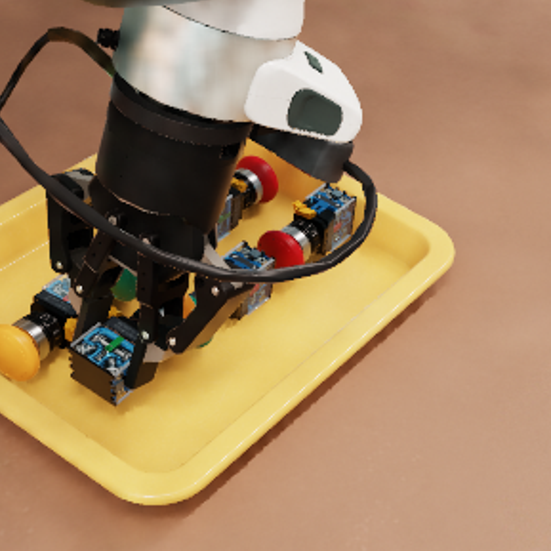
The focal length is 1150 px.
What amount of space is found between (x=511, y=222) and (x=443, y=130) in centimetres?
13.1

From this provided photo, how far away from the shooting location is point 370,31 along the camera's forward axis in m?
1.121

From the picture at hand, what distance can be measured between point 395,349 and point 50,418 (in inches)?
9.49

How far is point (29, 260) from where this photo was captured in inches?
32.30

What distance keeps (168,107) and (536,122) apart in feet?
1.712

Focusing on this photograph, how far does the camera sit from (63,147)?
0.929 meters

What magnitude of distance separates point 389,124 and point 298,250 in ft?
0.795

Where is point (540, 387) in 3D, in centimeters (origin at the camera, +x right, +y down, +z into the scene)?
(18.1, 7.7, 77.3)

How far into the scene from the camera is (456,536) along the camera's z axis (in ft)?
2.211

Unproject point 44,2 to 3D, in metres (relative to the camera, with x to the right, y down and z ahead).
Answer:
(-0.211, -0.251, 1.095)

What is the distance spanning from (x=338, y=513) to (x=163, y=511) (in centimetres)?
10.2

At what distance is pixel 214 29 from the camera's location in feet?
1.844

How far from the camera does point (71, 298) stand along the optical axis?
2.310 ft

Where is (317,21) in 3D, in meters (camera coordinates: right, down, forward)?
(0.041, -0.246, 1.124)

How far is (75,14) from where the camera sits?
42.76 inches

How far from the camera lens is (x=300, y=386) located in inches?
28.01

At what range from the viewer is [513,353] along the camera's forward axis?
0.797m
